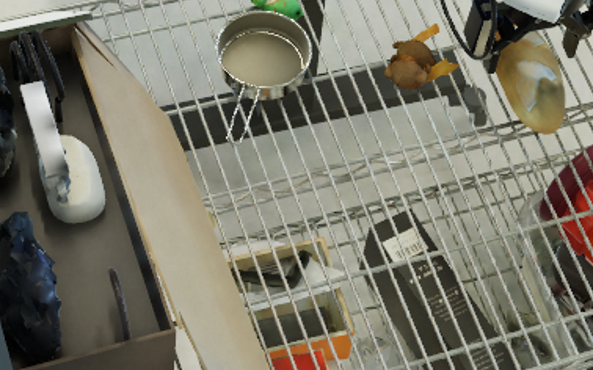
Looking at this photo, what's the depth of point 449,101 (meters)? Roughly is fine. Reply in plain English.
2.5 m, roughly.
Report the depth value at point 99,137. Answer in meters. Roughly is fine. Reply in plain English.
1.4 m or so.
Could you estimate how far the silver pot at 273,68 is from the camera (meters)? Roughly is fine. Reply in plain English.
I'd say 1.7 m.
Looking at this photo, would you say point 195,262 is nearer to the camera than point 424,284? Write 1 for yes and 0 for no.
1
The silver pot at 273,68 to point 3,212, how far (meters)? Roughly is fine. Reply in plain English.
Roughly 0.4 m in a straight line.
camera to point 88,315 distance pls
Answer in meters. Roughly is fine. Reply in plain English.
Roughly 1.3 m.
